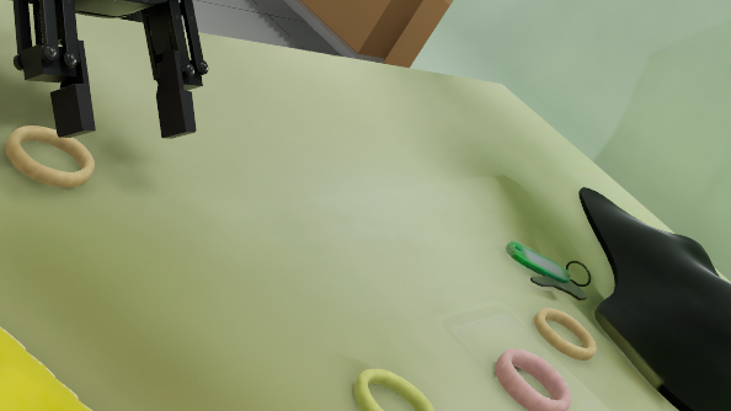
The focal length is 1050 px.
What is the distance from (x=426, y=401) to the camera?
18.07 inches

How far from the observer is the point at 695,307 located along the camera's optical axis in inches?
28.56

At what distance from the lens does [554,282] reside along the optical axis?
0.67 metres

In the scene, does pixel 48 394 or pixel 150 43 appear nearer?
pixel 48 394

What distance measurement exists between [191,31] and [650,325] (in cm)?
35.8

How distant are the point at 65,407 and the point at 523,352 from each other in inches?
10.89

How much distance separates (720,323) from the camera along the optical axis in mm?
712

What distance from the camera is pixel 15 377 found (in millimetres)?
330

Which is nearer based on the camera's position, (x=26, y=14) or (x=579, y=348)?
(x=26, y=14)

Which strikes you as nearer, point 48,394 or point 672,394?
point 48,394

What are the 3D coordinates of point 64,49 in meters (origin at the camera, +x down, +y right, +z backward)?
(-0.062, -0.120, -0.413)

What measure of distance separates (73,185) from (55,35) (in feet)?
0.24

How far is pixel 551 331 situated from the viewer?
0.59 meters

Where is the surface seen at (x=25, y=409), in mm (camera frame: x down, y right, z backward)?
(63, -105, -322)

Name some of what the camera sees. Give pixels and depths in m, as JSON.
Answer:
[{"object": "black cloth", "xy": [666, 299], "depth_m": 0.722}, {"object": "beige ring", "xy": [11, 148], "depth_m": 0.443}, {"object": "green key tag", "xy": [535, 259], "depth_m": 0.677}, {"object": "pink ring", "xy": [561, 404], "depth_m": 0.521}]

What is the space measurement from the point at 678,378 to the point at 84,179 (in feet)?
1.22

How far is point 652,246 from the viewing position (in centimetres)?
80.5

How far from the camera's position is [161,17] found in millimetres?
472
